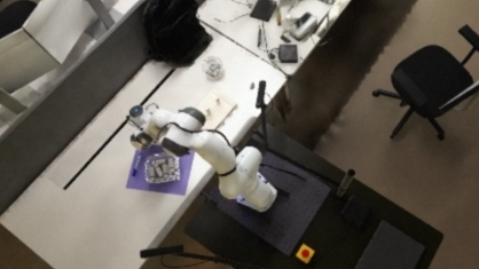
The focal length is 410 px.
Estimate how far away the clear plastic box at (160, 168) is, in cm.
215.5
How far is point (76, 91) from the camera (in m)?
2.110
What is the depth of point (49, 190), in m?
2.188
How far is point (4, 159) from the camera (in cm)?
194.5
